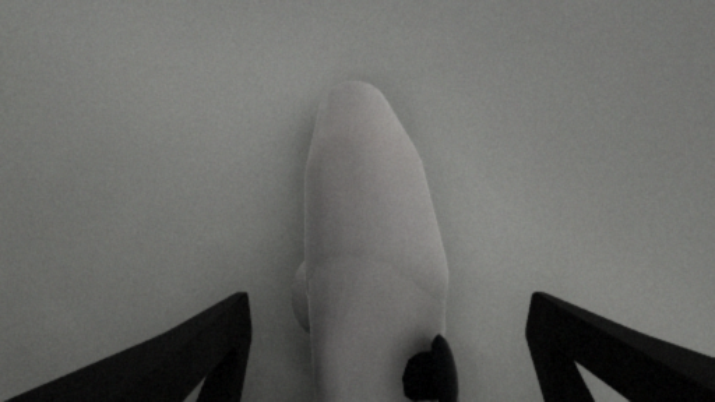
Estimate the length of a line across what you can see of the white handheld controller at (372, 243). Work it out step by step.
Real size ≈ 3.5 cm
Opposite edges: (304, 250), (441, 237)
Apparent size = √((441 − 304)² + (250 − 237)²) = 138 px
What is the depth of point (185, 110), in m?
0.178
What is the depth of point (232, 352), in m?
0.106
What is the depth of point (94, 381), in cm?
6.3
